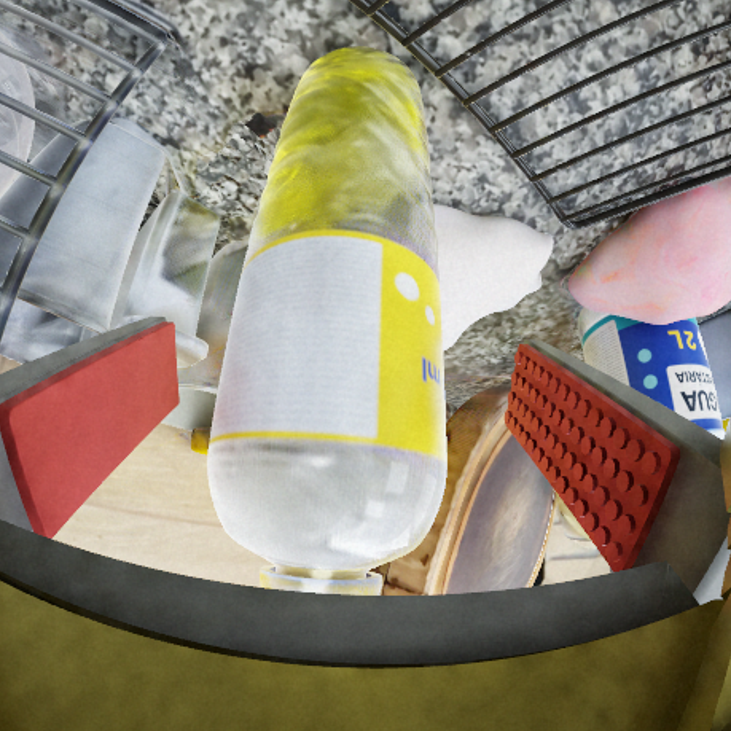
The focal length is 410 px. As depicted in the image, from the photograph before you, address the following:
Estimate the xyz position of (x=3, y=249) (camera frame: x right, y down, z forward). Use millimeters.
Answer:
(-142, -44, 109)

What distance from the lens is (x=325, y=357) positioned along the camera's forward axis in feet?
0.259

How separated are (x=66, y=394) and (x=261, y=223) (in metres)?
0.072

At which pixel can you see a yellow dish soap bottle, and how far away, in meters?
[351,344], 0.081 meters

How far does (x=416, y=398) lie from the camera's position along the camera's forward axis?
3.29 inches

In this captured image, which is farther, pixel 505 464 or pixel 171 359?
pixel 505 464

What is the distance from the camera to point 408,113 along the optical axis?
12.5 centimetres

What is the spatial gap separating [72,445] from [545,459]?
0.277 feet

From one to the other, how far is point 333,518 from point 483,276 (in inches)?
7.06

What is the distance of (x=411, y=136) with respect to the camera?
12.1 cm

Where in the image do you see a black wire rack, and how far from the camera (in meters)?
(64, 177), 0.098 meters

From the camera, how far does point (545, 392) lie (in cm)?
7.8

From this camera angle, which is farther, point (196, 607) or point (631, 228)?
point (631, 228)

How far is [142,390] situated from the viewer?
75 mm

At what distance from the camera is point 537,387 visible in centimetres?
8.2

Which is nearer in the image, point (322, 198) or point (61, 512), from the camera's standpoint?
point (61, 512)

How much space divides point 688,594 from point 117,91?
0.190 meters

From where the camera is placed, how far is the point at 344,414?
7.5 cm

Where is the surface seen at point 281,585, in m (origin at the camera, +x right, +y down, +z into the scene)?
(-0.018, 0.047, 0.076)
